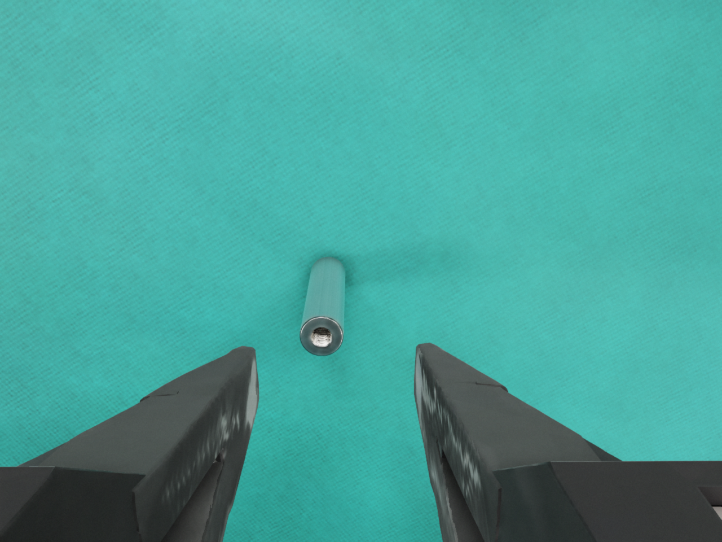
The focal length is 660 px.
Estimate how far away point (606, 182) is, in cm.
22.3
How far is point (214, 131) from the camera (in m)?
0.216
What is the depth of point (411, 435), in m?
0.255
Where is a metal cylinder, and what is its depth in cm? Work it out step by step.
Location: (327, 283)
Opposite edges: (304, 305), (343, 307)
Apparent size = sqrt((343 - 304)^2 + (307 - 305)^2) = 39 px
Actual size ≈ 1.2 cm
Depth = focal length * actual size / apparent size = 660 * 1.2 / 39 = 20.3 cm
